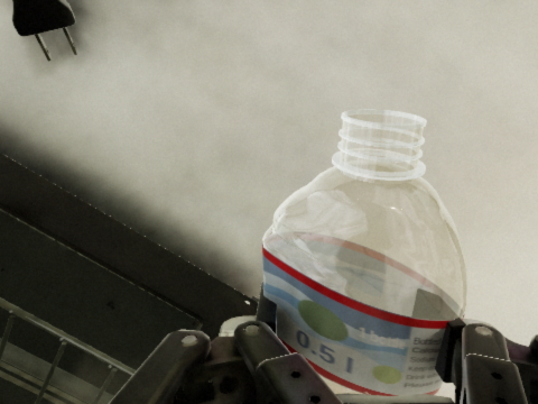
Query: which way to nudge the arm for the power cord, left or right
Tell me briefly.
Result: Left!
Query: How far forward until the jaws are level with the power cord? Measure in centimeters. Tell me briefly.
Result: 2.7 centimeters from the fingertips.
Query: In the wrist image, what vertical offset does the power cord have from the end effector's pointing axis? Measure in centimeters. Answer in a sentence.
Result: Move 12.8 centimeters up.
